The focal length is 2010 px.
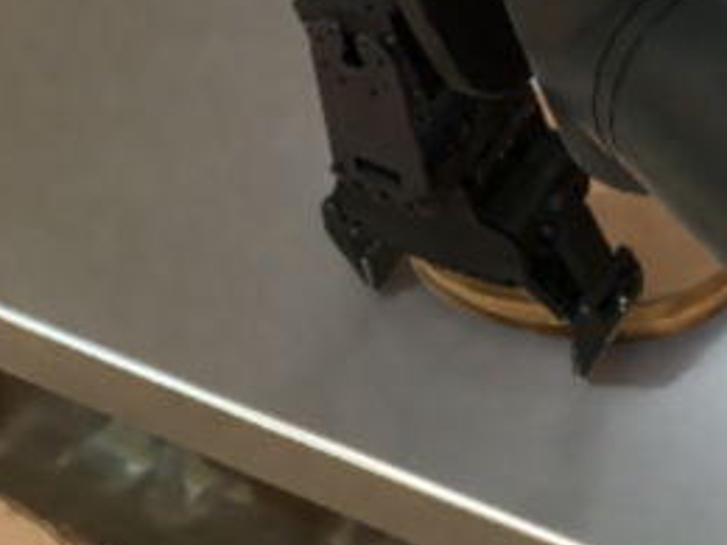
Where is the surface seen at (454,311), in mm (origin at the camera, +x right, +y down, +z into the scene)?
(40, 17, 876)

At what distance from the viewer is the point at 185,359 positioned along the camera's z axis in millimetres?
857

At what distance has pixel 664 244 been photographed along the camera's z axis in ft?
2.851

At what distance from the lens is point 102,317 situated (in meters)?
0.878

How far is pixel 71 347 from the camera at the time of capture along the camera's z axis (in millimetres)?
870

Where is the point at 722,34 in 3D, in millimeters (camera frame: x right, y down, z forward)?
(101, -67, 565)

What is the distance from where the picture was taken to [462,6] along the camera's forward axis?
66.0 centimetres

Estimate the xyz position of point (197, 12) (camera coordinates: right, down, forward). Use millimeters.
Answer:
(-84, -133, 1052)

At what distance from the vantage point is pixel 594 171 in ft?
2.171

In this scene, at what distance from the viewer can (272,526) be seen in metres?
1.436

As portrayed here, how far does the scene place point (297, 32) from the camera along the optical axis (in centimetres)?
103.7

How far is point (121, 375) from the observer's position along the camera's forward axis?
863 millimetres
